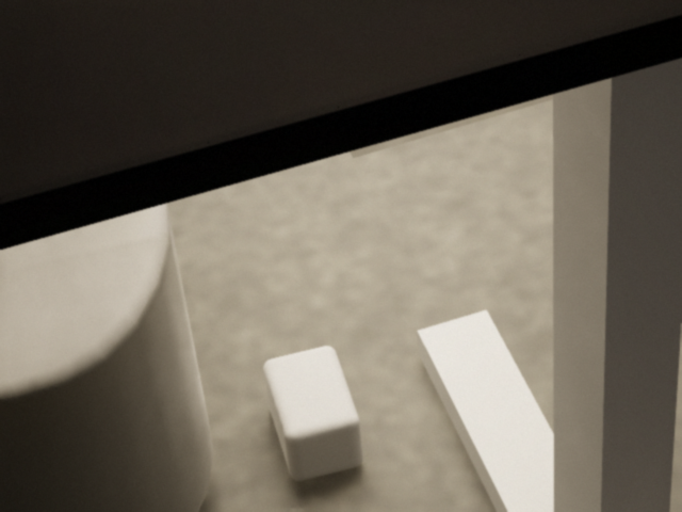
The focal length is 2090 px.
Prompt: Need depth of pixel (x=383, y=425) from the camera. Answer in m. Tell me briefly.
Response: The depth at pixel (x=383, y=425) is 1.7 m.

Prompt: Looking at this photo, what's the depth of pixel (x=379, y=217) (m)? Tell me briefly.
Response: The camera sees pixel (x=379, y=217) at a depth of 1.9 m.

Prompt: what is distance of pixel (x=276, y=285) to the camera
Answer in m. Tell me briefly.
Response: Pixel (x=276, y=285) has a depth from the camera of 1.8 m.

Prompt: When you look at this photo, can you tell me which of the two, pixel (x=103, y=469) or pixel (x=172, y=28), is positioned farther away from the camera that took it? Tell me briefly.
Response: For pixel (x=103, y=469) versus pixel (x=172, y=28), the deeper object is pixel (x=103, y=469).

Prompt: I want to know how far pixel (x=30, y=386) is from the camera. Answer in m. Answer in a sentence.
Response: As far as I can tell, pixel (x=30, y=386) is 1.4 m from the camera.

